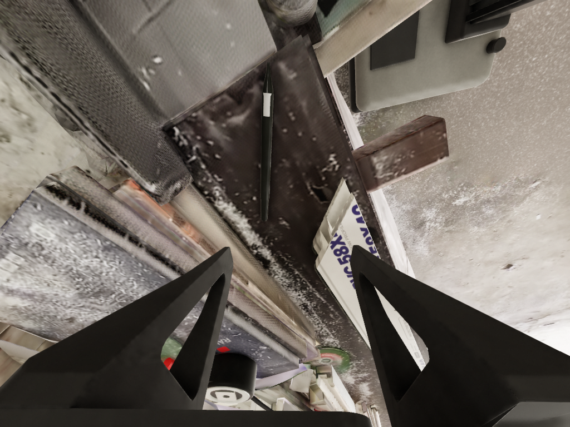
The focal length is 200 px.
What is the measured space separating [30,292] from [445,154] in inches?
14.96

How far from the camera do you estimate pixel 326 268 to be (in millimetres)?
184

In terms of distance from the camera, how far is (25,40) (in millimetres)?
95

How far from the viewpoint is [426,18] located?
636mm

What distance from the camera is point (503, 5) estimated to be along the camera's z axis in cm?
47.1

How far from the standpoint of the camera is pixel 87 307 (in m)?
0.174

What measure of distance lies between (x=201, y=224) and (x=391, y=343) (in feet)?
0.529

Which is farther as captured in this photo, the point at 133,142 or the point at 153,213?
the point at 153,213

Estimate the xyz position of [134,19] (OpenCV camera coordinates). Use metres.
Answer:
(-0.099, -0.128, 0.129)

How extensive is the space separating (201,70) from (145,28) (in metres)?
0.040

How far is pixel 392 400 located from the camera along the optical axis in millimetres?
73

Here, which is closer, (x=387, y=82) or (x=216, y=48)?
(x=216, y=48)

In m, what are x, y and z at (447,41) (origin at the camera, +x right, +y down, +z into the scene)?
(0.538, -0.570, 0.650)

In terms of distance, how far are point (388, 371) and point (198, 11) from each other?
0.221m

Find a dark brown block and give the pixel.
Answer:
[427, 138]

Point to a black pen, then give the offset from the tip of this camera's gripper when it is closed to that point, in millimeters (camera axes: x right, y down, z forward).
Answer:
(264, 174), offset (-21, -57, 58)

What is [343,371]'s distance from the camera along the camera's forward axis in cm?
38.6

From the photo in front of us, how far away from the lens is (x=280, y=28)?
153 mm
